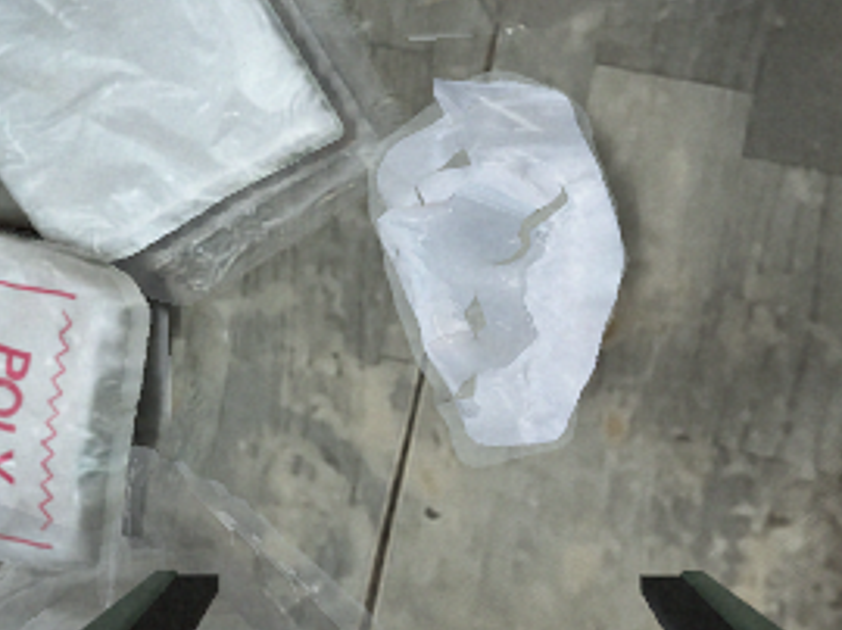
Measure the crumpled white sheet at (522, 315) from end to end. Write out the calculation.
Actual size ≈ 15.0 cm
Opposite edges: (457, 81), (560, 448)
Size in the image = sqrt((560 - 457)^2 + (448 - 81)^2) = 381 px
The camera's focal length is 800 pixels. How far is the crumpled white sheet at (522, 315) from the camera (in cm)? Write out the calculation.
Depth = focal length * actual size / size in the image = 800 * 15.0 / 381 = 31.5 cm
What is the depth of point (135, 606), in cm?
12.8
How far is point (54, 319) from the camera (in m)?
0.398
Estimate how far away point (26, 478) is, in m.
0.402
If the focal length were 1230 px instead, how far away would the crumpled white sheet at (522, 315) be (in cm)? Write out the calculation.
Depth = focal length * actual size / size in the image = 1230 * 15.0 / 381 = 48.4 cm
